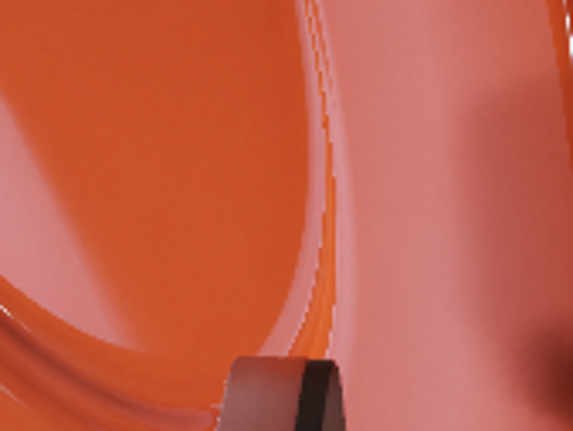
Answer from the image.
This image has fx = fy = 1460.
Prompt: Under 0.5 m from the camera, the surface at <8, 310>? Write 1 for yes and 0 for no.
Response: 1

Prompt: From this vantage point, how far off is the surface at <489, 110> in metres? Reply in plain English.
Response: I'd say 0.093 m.

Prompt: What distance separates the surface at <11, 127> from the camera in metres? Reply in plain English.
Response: It's 0.202 m away.

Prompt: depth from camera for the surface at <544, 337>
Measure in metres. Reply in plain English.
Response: 0.099 m or so.

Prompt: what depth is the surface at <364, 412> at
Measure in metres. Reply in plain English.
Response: It's about 0.137 m away.

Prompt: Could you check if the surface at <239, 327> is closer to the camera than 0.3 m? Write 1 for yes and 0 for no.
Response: 1

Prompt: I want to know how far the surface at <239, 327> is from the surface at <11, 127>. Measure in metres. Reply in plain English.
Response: 0.046 m

